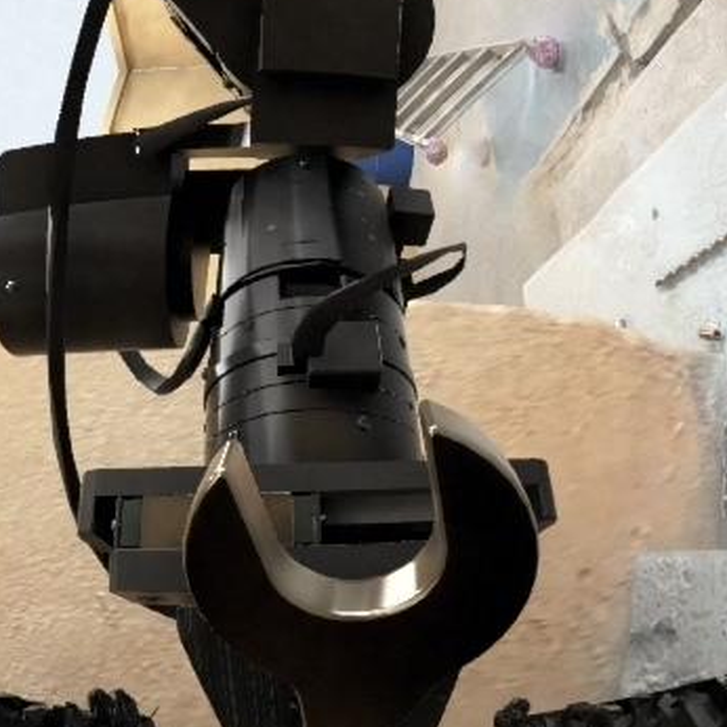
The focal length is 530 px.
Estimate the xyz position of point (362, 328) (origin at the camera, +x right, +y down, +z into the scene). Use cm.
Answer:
(0.0, -0.8, 11.9)

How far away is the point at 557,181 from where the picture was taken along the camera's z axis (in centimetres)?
147.7

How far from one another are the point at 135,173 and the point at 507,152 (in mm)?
1897

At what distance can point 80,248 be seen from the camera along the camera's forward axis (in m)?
0.134

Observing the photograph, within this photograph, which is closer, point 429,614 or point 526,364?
point 429,614

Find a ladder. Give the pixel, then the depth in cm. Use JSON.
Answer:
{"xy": [435, 148], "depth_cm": 154.4}

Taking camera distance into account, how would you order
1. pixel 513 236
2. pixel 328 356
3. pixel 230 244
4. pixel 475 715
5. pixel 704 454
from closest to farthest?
pixel 328 356, pixel 230 244, pixel 475 715, pixel 704 454, pixel 513 236

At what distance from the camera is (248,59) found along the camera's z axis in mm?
120

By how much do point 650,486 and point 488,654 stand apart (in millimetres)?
174

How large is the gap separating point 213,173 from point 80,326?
0.065 meters

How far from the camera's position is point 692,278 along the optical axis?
452 millimetres

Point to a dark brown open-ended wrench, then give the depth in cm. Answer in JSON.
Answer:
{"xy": [362, 629], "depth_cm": 4.4}

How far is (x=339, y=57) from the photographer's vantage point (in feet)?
0.368

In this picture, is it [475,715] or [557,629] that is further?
[557,629]

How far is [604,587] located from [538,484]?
0.277 meters

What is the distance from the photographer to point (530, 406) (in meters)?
0.352

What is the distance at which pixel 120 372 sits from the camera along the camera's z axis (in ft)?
1.023

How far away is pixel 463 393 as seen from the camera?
34.6cm

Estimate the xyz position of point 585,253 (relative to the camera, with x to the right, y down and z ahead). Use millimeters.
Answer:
(285, -152, 648)
